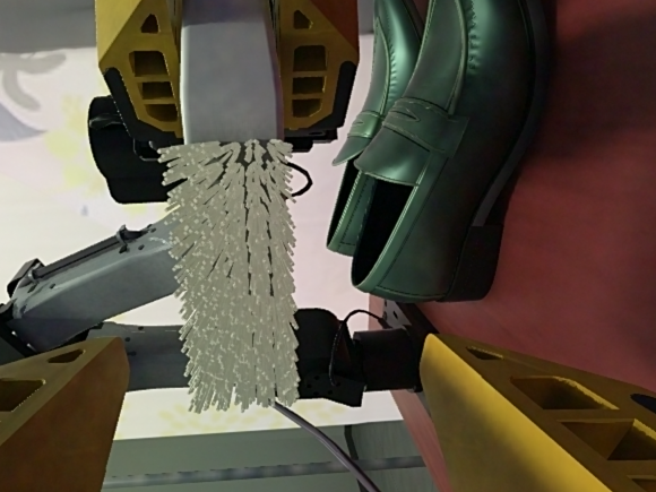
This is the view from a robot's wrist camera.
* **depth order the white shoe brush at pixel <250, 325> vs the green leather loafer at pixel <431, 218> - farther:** the green leather loafer
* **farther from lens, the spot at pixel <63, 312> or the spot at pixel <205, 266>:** the spot at pixel <63, 312>
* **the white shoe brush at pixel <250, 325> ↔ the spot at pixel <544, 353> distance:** 232 mm
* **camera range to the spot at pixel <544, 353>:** 281 mm
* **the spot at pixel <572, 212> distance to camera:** 249 mm
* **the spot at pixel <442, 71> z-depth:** 273 mm
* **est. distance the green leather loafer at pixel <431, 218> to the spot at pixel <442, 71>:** 99 mm
